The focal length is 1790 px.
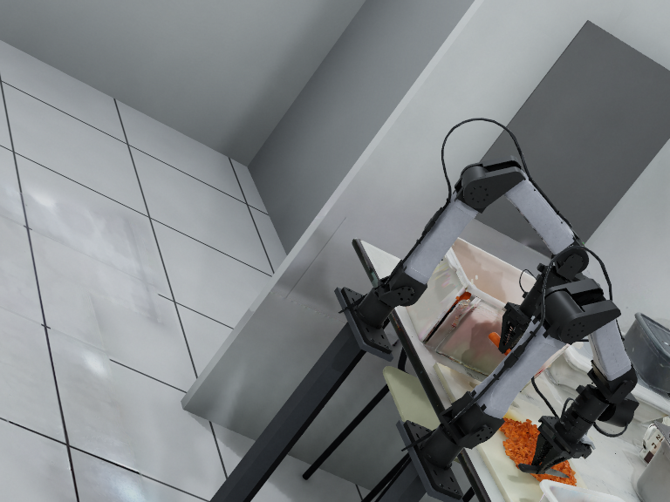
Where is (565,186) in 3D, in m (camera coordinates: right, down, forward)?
(0.608, -0.169, 4.724)

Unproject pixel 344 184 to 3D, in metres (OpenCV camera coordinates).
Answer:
(0.023, -0.171, 4.595)

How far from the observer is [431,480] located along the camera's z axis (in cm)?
328.3

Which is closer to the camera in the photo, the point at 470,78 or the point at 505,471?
the point at 505,471

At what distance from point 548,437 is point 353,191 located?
4.192 feet

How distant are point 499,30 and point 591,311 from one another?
137.7 cm

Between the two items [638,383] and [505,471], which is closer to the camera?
[505,471]

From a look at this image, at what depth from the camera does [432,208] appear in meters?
4.672

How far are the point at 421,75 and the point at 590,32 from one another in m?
0.436

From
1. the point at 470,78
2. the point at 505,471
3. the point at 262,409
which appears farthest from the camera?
the point at 262,409

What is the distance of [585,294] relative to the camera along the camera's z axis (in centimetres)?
331.1

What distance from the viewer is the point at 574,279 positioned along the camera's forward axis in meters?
3.675

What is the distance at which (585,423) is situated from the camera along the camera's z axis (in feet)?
11.337

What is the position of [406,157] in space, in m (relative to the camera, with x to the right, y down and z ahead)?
(0.184, -0.239, 4.572)

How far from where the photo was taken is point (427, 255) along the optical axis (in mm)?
3650

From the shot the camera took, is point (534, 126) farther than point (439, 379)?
Yes

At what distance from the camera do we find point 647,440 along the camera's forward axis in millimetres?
4262

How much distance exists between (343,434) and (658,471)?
119.1 cm

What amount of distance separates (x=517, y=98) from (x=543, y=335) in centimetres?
141.7

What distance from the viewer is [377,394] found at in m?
4.796

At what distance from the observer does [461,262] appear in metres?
4.041

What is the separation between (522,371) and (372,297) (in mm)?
508

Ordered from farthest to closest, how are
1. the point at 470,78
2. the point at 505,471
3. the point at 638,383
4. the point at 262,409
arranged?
1. the point at 262,409
2. the point at 470,78
3. the point at 638,383
4. the point at 505,471
